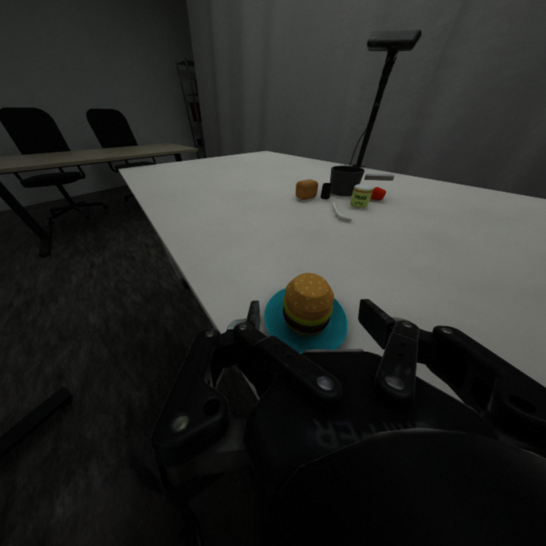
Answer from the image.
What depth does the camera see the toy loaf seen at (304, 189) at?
0.502 metres
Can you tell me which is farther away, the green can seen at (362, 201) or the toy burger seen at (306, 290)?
the green can
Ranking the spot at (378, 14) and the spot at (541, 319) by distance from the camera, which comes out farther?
the spot at (378, 14)
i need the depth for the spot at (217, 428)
0.062 metres
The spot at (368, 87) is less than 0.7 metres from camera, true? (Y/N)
N
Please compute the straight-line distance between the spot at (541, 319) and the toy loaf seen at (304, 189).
0.465 metres
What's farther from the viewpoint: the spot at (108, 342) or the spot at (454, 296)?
the spot at (108, 342)
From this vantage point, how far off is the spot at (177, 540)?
0.592 metres
